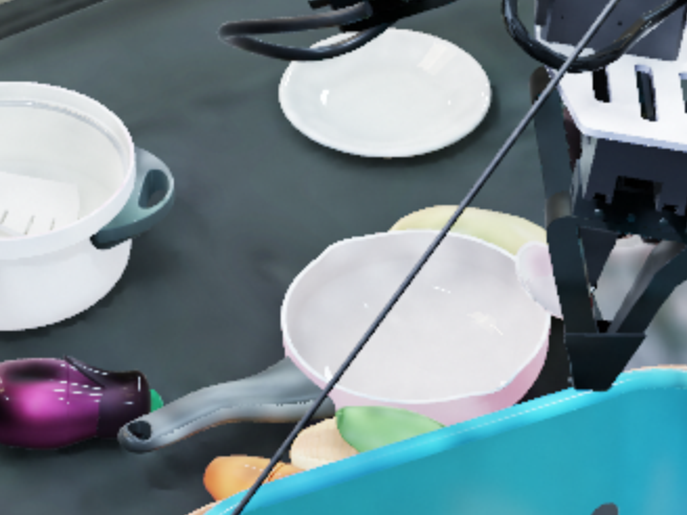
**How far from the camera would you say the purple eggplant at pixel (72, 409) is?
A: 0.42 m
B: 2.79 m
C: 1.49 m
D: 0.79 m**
C: 1.49 m

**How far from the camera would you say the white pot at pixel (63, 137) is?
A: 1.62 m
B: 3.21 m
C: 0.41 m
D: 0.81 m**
A: 1.62 m

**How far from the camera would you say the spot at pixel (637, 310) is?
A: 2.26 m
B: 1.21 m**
B: 1.21 m

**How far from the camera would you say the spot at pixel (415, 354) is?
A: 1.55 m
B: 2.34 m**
A: 1.55 m

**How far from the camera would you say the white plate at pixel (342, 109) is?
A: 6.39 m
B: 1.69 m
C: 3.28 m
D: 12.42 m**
B: 1.69 m

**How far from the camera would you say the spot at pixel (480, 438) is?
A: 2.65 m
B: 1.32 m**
B: 1.32 m

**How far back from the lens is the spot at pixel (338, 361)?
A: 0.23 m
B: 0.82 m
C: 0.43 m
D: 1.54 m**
D: 1.54 m

